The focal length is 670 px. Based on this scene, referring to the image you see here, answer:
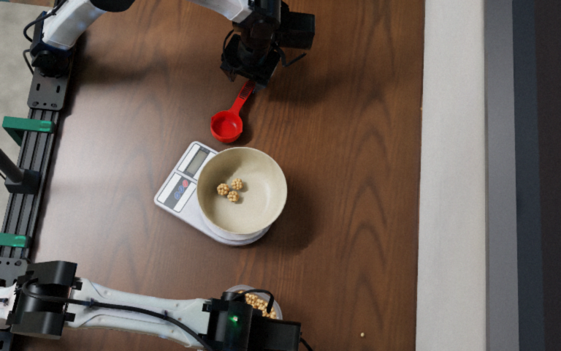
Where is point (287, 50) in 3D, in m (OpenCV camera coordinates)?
(0.015, -0.268, 1.436)

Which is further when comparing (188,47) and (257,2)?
(188,47)

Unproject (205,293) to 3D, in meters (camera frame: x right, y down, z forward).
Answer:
(-0.142, 0.224, 1.266)

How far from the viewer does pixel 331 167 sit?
4.470ft

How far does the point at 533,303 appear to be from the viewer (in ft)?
2.83

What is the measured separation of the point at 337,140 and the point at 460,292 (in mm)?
454

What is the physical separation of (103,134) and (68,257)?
0.833 feet

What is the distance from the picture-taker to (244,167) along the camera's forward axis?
129.8 cm

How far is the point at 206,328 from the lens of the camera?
87.1cm

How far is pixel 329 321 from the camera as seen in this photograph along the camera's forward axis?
1.27 meters

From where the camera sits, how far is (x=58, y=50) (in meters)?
1.23

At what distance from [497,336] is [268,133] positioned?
648 millimetres

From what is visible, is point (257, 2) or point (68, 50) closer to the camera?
point (257, 2)

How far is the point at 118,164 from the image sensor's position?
133.0 centimetres

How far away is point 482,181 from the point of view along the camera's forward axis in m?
1.00

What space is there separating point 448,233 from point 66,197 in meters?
0.73

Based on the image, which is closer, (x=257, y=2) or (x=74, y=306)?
(x=74, y=306)
